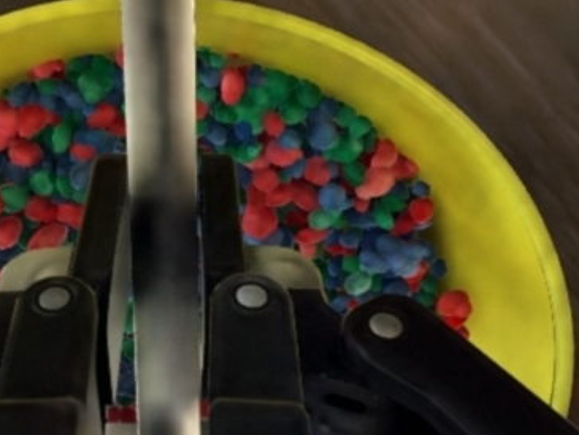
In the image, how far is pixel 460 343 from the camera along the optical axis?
107 mm

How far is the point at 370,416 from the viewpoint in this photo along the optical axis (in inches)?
4.39

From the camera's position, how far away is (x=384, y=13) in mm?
200

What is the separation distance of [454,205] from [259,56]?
55mm

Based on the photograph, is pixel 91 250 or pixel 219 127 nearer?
pixel 91 250

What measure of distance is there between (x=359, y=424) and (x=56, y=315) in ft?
0.150

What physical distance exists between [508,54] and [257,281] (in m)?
0.126

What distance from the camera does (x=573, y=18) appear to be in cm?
20.6

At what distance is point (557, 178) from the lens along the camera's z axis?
22.6cm

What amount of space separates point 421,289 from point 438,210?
0.024 meters

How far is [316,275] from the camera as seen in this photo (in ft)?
0.408

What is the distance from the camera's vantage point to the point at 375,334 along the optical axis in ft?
0.352

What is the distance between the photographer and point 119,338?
0.429 ft

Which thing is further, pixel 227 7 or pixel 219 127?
pixel 219 127

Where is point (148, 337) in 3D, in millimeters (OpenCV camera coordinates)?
(-27, 23, 144)

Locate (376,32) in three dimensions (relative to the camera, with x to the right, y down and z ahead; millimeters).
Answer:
(23, -50, 202)

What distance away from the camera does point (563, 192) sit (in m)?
0.228

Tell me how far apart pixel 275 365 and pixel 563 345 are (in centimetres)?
8.7

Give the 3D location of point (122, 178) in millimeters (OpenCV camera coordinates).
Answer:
(-31, -7, 137)

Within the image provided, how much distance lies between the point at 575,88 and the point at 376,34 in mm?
57
